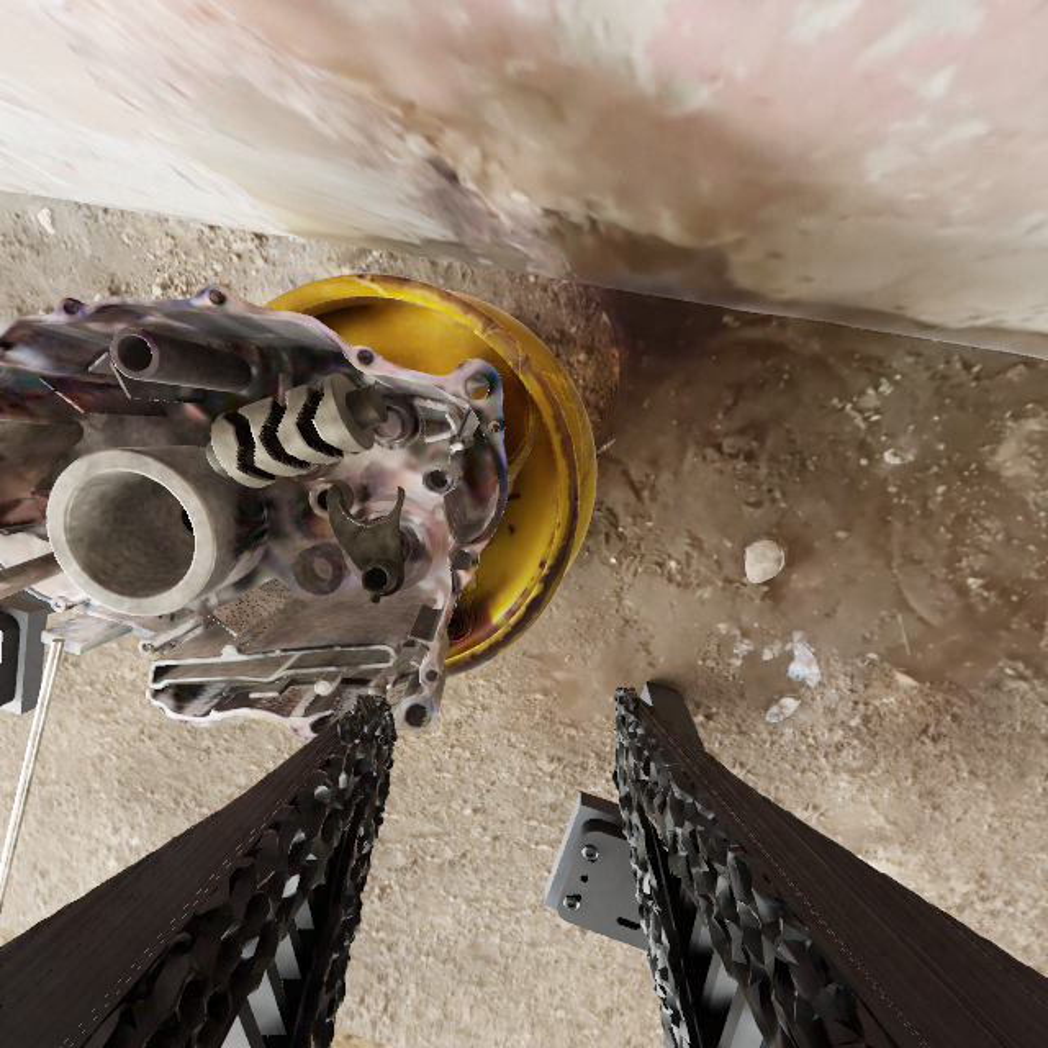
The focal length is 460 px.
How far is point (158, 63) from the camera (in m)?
0.252
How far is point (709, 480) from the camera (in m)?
0.488
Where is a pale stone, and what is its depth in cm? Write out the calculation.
Position in the image: (765, 559)
Opposite edges: (764, 540), (764, 581)
Apparent span = 581 - 540 = 41 px
Real span ~ 4.2 cm
Distance from the camera = focal length * real span / apparent span = 460 * 4.2 / 41 = 47.1 cm
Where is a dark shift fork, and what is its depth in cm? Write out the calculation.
Position in the image: (382, 547)
Opposite edges: (339, 544), (402, 545)
Apparent span = sqrt((402 - 339)**2 + (545 - 544)**2) = 63 px
Real span ~ 3.2 cm
Distance from the camera = focal length * real span / apparent span = 460 * 3.2 / 63 = 23.4 cm
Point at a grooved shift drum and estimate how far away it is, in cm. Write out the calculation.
Position in the image: (347, 426)
Opposite edges: (208, 461), (383, 401)
Apparent span = sqrt((383 - 208)**2 + (461 - 401)**2) = 185 px
Real span ~ 8.4 cm
Distance from the camera = focal length * real span / apparent span = 460 * 8.4 / 185 = 20.9 cm
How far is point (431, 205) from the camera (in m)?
0.358
